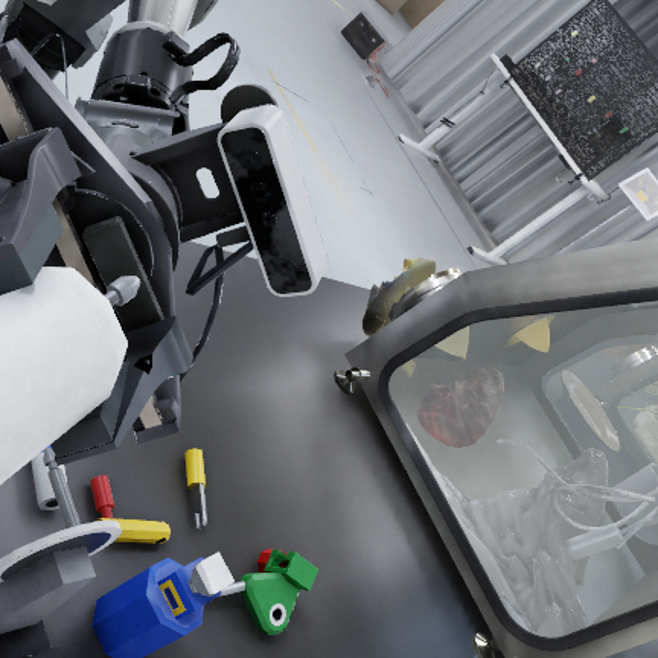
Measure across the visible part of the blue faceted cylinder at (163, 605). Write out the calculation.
Physical size: about 5.4 cm
Edges: (144, 570), (181, 637)
Apparent size = sqrt((181 - 144)^2 + (637 - 570)^2) = 77 px
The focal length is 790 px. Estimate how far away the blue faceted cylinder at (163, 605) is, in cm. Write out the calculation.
Distance from the camera = focal length * physical size / apparent size = 790 * 5.4 / 77 = 55.4 cm
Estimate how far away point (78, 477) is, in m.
0.67
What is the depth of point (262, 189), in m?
0.31
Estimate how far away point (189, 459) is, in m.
0.77
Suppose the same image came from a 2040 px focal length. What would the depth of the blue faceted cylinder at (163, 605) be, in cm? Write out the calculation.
Distance from the camera = focal length * physical size / apparent size = 2040 * 5.4 / 77 = 143.1 cm
